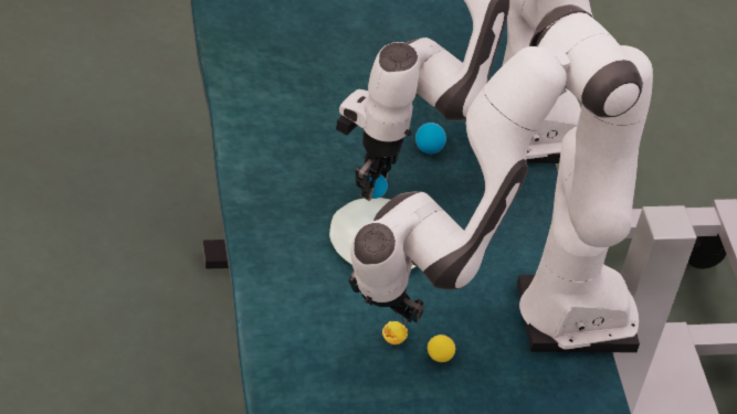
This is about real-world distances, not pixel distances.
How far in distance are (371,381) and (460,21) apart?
1049 millimetres

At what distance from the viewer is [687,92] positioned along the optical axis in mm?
5438

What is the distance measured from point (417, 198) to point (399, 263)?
0.114 meters

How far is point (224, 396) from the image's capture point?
4.489 metres

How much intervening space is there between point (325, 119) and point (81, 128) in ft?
3.648

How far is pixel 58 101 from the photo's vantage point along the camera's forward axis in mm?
5080

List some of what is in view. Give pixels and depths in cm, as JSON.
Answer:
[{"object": "large blue ball", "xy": [429, 137], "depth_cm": 402.9}]

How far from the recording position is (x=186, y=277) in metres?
4.722

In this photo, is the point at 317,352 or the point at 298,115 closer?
the point at 317,352

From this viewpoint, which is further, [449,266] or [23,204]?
[23,204]

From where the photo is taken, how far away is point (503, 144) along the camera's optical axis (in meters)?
3.252

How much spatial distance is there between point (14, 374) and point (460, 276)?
4.878 feet

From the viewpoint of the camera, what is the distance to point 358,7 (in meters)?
4.366

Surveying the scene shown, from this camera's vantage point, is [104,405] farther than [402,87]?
Yes

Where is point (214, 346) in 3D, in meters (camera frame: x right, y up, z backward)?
(-0.347, -0.315, -4.588)

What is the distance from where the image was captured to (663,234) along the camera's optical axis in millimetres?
3972

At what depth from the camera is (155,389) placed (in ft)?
14.691

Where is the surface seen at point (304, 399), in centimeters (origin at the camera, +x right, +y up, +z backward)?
(-11.3, -34.0, -358.5)
